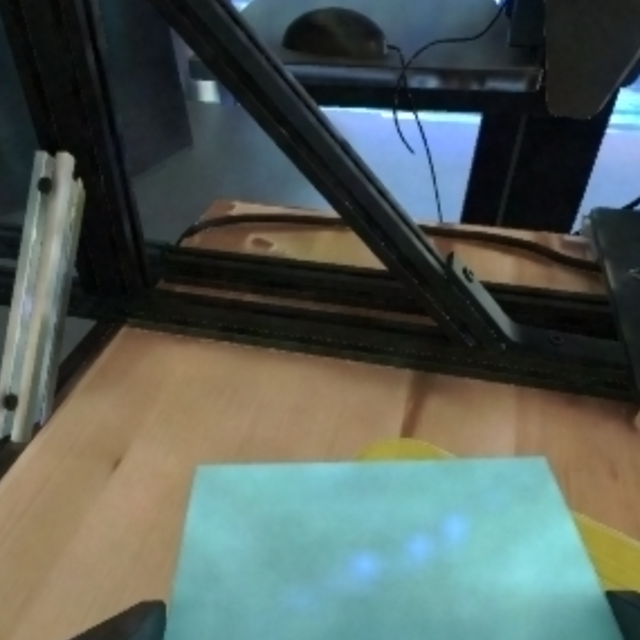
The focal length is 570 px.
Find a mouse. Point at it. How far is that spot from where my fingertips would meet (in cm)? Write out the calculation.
Where the fingertips would meet: pixel (382, 629), depth ≈ 10.3 cm
Mouse: pixel (313, 25), depth ≈ 58.2 cm
Ahead = object depth − fingertip depth = 58.2 − 10.3 = 47.9 cm
Right of the fingertips ≈ 0.7 cm
Down from the fingertips ≈ -41.7 cm
Total distance = √(ahead² + right² + down²) = √(47.9² + 0.7² + (-41.7)²) = 63.5 cm
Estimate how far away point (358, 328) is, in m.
0.328
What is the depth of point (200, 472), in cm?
12.5
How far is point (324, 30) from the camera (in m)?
0.578
